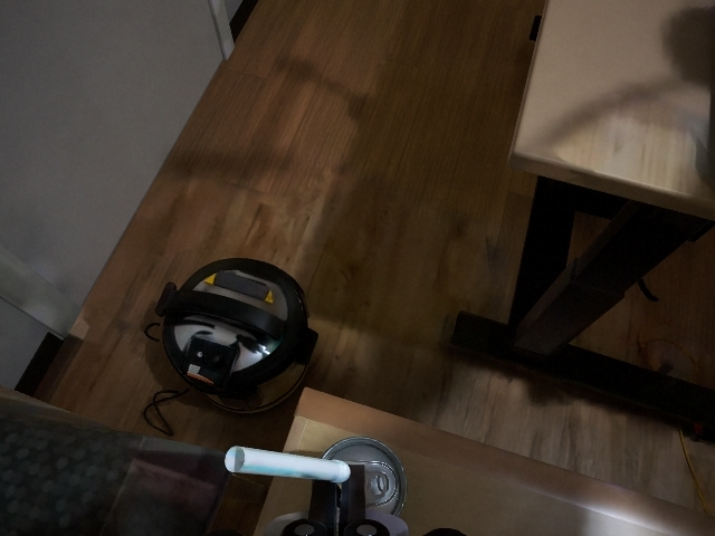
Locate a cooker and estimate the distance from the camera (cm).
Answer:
[249, 357], 97.2 cm

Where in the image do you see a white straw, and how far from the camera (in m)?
[289,468], 0.139 m

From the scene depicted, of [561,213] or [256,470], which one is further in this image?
[561,213]

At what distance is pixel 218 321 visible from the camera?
996 millimetres

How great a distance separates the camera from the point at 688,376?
4.003 ft

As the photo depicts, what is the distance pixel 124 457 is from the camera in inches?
26.73

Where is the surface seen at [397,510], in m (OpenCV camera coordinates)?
(0.022, 0.138, 0.302)

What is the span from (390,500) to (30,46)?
97.6 cm

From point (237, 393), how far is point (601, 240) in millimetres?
670

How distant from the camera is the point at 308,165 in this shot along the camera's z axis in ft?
4.754

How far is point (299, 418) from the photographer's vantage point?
423 mm

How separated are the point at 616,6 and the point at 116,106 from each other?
1.009m

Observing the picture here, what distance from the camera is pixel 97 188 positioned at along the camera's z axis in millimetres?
1191

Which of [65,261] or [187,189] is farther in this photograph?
[187,189]

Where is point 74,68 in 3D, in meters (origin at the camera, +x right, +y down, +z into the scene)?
(-0.542, -0.382, 1.019)

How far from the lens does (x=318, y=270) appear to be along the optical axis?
51.80 inches

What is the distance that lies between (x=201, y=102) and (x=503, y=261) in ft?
3.149

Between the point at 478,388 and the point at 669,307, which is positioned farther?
the point at 669,307

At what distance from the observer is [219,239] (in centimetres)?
134.8
